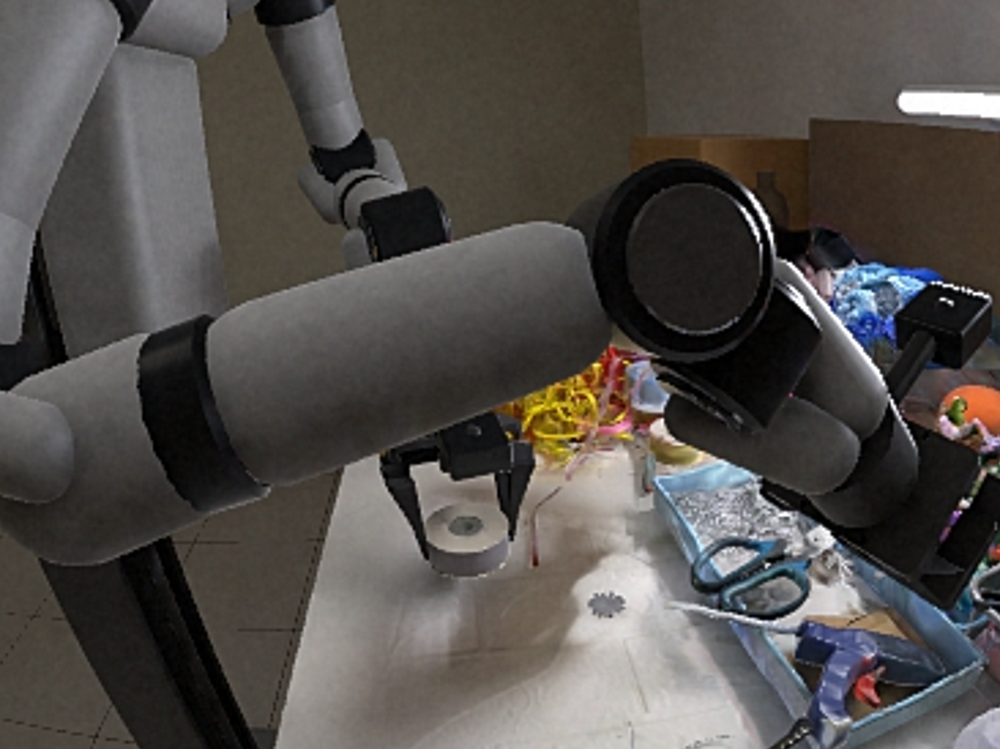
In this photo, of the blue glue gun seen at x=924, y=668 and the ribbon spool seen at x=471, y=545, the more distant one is the ribbon spool.
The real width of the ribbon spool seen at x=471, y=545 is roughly 6.1 centimetres.
